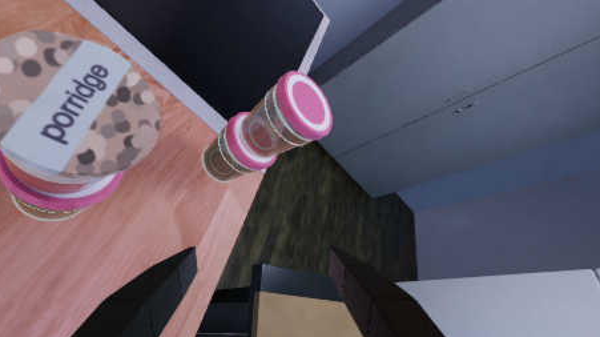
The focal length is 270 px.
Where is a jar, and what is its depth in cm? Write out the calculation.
Position in the image: (266, 133)
Edges: (241, 137), (324, 95)
Apparent size = sqrt((324 - 241)^2 + (137 - 95)^2) = 93 px
Actual size ≈ 11.3 cm
Distance from the camera = focal length * actual size / apparent size = 270 * 11.3 / 93 = 32.8 cm
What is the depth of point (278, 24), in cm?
70.3
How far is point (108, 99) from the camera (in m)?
0.167
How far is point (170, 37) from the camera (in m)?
0.444
